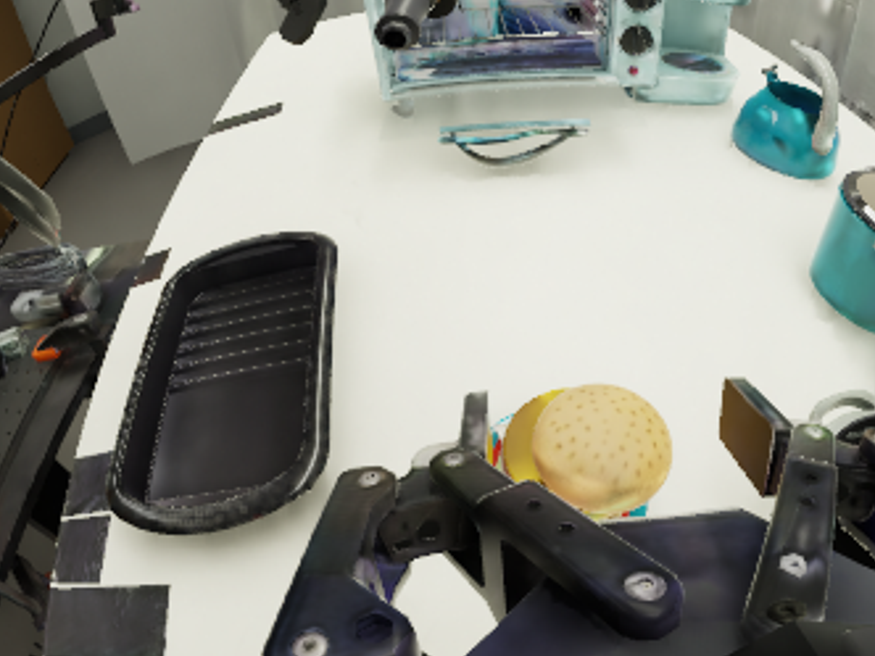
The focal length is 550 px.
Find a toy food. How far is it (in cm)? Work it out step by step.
Pixel: (628, 467)
Edges: (533, 447), (671, 447)
Apparent size = 671 − 533 = 138 px
Physical size ≈ 6.2 cm
Distance = focal length × physical size ÷ apparent size = 550 × 6.2 ÷ 138 = 24.7 cm
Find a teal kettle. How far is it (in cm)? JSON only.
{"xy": [768, 122], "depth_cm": 46.0}
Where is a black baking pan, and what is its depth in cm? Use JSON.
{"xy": [230, 433], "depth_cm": 32.5}
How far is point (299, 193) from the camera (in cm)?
49.2
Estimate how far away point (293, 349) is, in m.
0.363
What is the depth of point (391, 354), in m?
0.359
